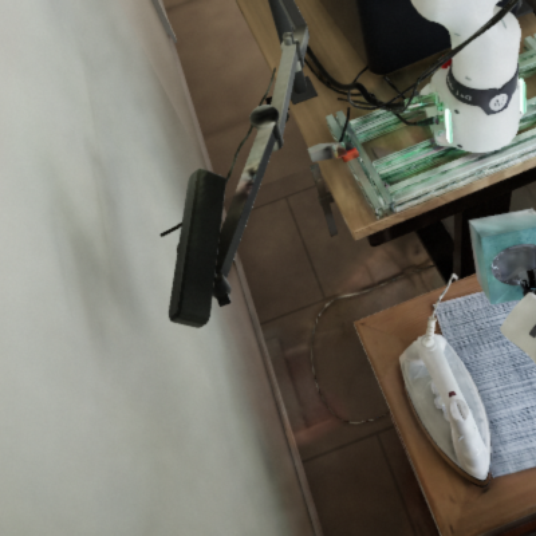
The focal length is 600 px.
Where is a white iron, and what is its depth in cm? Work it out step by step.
Position in the image: (425, 362)
Opposite edges: (415, 341), (487, 485)
Size in the image = √((487 - 415)² + (485 - 341)²) = 161 px
Physical size ≈ 25.0 cm
Depth = focal length × physical size / size in the image = 600 × 25.0 / 161 = 93.2 cm
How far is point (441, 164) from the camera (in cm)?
119.4
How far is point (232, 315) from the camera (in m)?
1.513
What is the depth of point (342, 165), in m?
1.235
